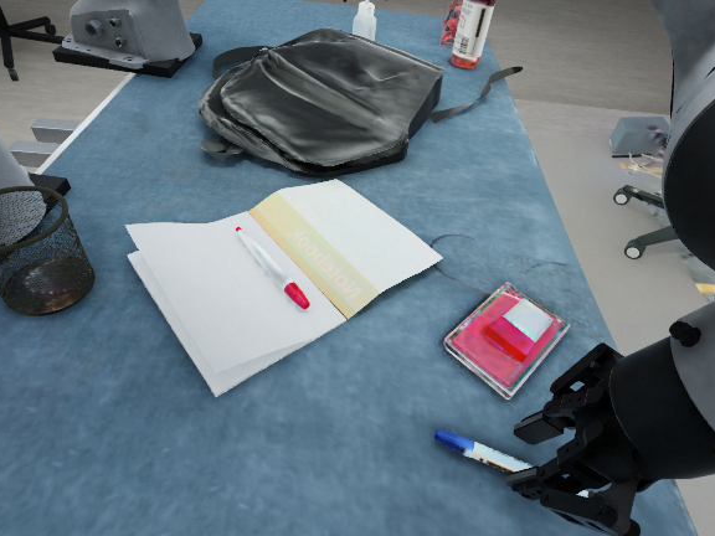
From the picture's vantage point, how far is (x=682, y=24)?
0.231 meters

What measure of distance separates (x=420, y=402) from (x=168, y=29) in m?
0.772

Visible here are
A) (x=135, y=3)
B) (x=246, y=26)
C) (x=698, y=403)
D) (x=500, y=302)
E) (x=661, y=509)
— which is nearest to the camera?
(x=698, y=403)

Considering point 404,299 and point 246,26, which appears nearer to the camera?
point 404,299

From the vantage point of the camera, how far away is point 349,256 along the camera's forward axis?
0.521m

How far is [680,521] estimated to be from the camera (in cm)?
36.5

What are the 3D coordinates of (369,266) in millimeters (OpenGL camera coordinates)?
(14, 2, -513)

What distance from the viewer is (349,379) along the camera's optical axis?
0.429 metres

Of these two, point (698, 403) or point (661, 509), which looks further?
point (661, 509)

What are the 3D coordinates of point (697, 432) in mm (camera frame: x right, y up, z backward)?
(173, -84, -224)

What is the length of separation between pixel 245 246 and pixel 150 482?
0.870ft

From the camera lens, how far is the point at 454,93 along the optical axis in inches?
34.98

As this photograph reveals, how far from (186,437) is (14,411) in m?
0.145

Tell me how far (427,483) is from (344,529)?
0.250 ft

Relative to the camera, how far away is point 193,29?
0.979m

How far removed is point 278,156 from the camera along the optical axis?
64.3cm

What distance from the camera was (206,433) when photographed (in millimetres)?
382
